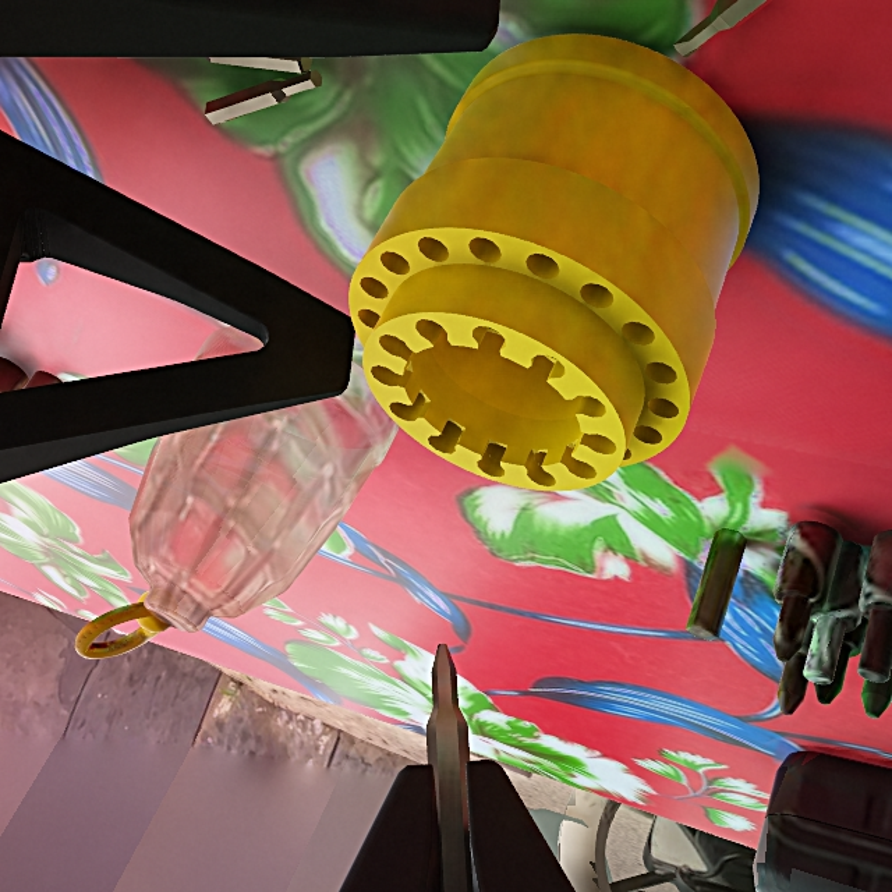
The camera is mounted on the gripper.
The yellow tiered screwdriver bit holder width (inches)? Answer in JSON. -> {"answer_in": 2}
